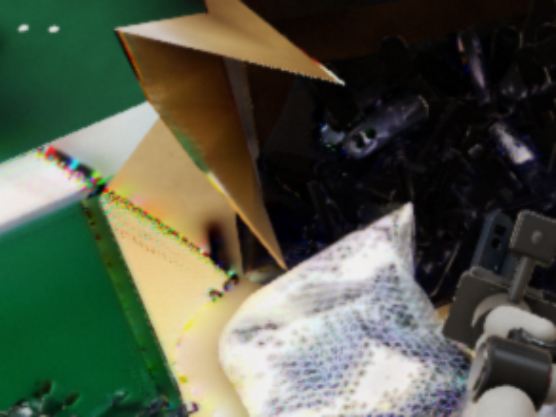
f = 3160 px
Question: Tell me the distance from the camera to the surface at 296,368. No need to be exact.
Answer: 3.0 metres.

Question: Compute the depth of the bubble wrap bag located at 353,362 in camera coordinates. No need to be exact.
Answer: 3.0 metres.

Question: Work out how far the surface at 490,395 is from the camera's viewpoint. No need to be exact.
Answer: 2.8 metres.

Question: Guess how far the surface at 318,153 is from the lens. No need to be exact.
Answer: 3.1 metres.

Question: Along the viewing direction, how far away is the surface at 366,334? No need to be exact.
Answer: 3.0 metres.

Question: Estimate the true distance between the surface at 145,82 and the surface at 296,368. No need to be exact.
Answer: 0.3 metres.

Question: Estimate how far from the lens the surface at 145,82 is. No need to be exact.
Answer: 3.1 metres.

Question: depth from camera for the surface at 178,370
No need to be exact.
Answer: 3.1 metres.

